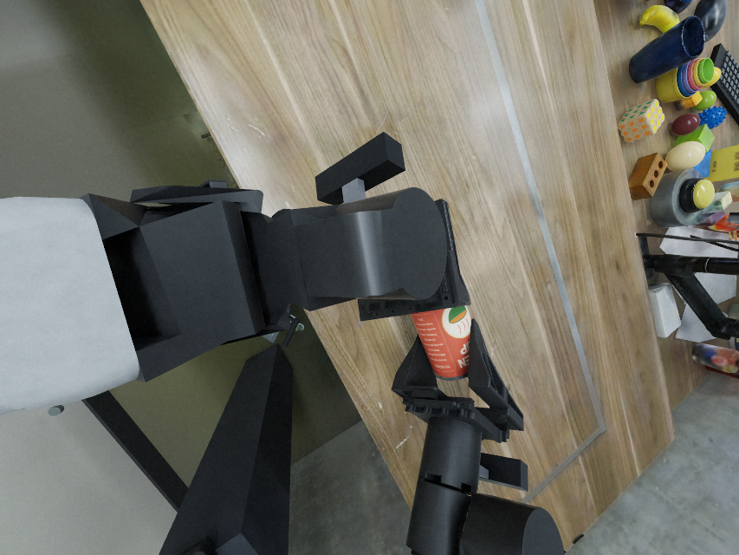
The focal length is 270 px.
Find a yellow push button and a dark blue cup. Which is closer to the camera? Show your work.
Yellow push button: pixel (690, 200), depth: about 68.1 cm
Dark blue cup: pixel (690, 35), depth: about 60.3 cm
Compare the depths: 60.3 < 68.1
Closer: dark blue cup
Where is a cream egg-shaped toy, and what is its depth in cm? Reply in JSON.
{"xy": [691, 159], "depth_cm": 67.8}
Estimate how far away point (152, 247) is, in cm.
10.4
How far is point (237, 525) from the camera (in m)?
0.42
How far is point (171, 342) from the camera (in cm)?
10.7
